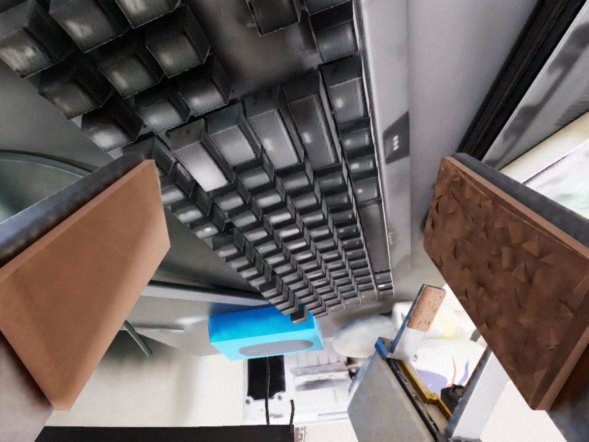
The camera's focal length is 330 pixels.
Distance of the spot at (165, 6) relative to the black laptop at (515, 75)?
164 millimetres.
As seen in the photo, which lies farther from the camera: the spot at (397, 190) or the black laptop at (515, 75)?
The spot at (397, 190).
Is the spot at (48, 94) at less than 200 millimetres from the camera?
Yes.
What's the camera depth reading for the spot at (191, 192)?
180 millimetres.
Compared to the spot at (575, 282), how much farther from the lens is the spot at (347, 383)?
581 millimetres.
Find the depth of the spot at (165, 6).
106 millimetres.
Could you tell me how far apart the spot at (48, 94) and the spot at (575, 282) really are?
157 millimetres.
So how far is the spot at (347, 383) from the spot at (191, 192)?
566 millimetres.
